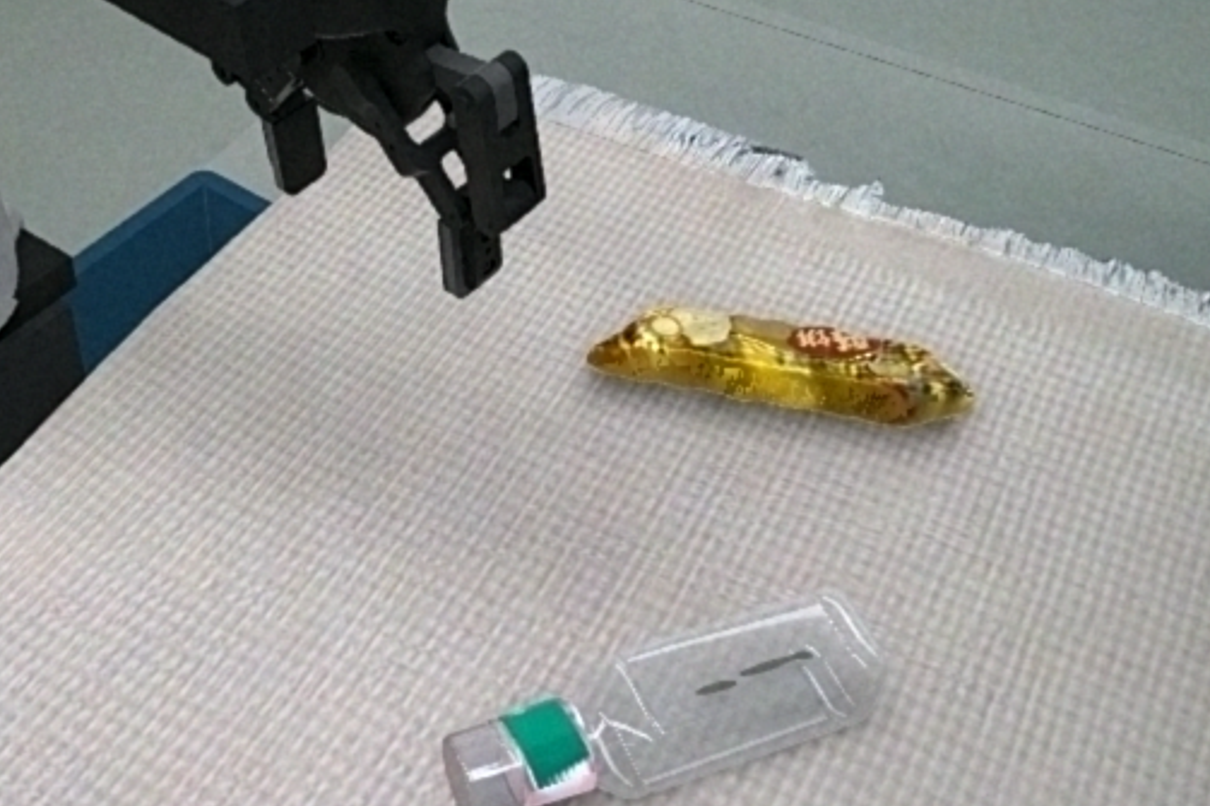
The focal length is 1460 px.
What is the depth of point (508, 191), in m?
0.490
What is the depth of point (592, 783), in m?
0.660
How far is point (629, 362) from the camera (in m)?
0.860
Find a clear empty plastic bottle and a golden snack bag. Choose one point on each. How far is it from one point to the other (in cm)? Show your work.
Clear empty plastic bottle: pixel (785, 662), depth ≈ 67.7 cm
Golden snack bag: pixel (701, 350), depth ≈ 85.3 cm
Gap across the image ≈ 14.6 cm
Depth gap = 85.3 − 67.7 = 17.6 cm
Total distance = √(gap across the image² + depth gap²) = √(14.6² + 17.6²) = 22.9 cm
